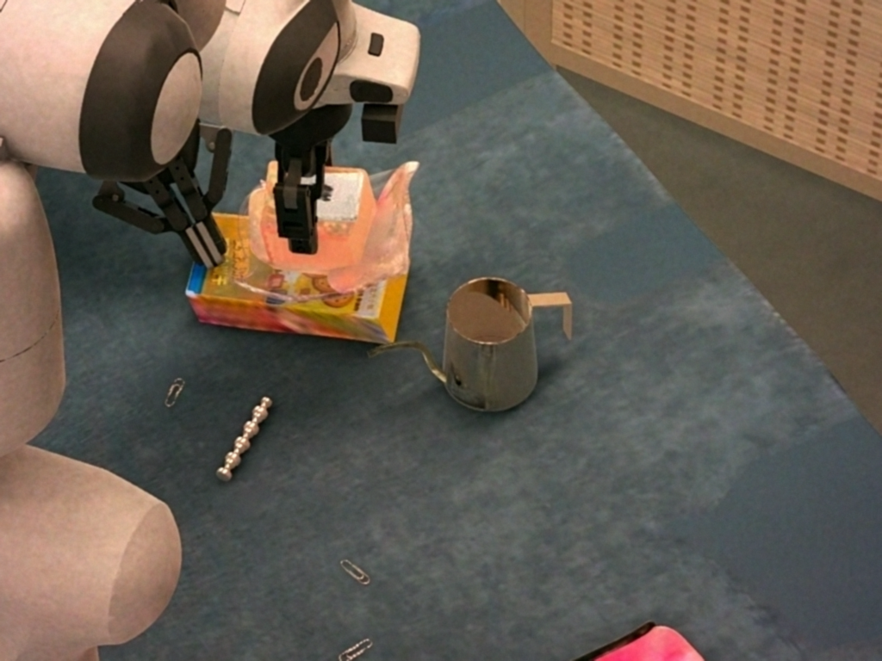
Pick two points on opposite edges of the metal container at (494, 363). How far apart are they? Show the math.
True span ≈ 9.9 cm
Opposite edges: (449, 299), (521, 401)
Apparent span = √((521 - 449)² + (401 - 299)²) = 125 px
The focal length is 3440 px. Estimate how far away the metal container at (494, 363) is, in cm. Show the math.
Distance = focal length × true span / apparent span = 3440 × 9.9 / 125 = 272.4 cm
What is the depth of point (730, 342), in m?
2.704
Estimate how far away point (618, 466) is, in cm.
263.0
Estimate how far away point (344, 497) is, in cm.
261.7
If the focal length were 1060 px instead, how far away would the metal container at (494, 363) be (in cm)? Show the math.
Distance = focal length × true span / apparent span = 1060 × 9.9 / 125 = 84.0 cm
